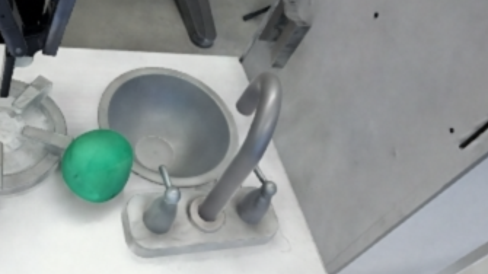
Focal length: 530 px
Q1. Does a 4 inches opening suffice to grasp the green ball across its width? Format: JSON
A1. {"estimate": true}

